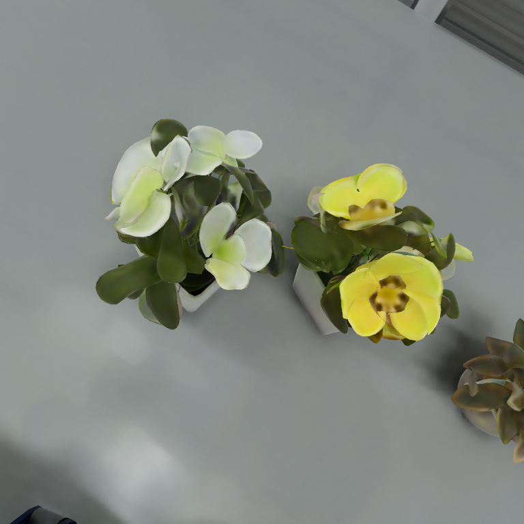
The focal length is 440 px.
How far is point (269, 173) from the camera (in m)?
0.430
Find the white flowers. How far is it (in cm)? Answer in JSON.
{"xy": [168, 245], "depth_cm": 24.6}
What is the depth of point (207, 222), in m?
0.245
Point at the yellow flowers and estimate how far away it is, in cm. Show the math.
Pixel: (384, 245)
Edges: (331, 182), (422, 338)
Size in pixels = sqrt((422 - 331)^2 + (338 - 182)^2) = 181 px
Physical size ≈ 10.9 cm
Distance = focal length * physical size / size in pixels = 440 * 10.9 / 181 = 26.5 cm
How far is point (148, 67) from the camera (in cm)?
45.1
